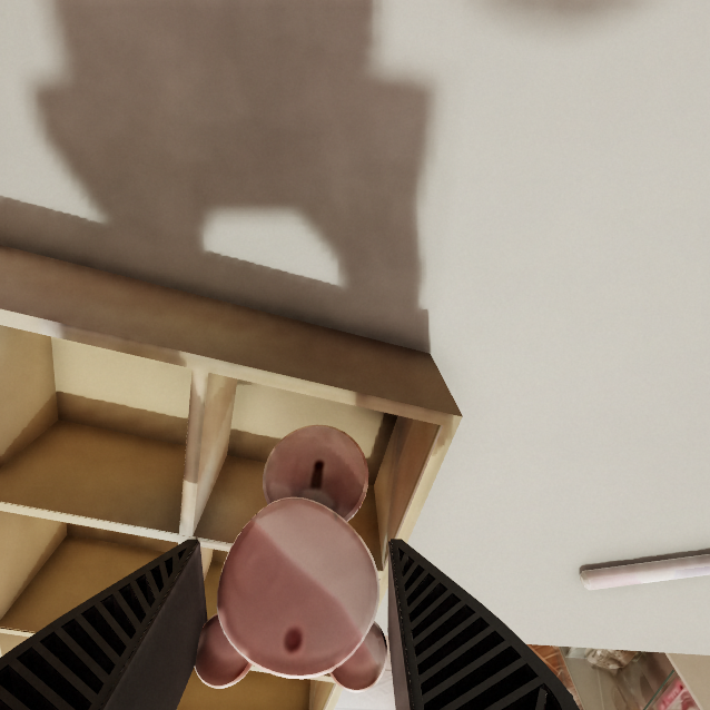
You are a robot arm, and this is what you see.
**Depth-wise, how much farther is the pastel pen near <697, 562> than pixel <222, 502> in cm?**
5.2

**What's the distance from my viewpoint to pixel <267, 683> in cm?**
22.9

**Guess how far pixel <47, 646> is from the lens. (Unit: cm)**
7.3

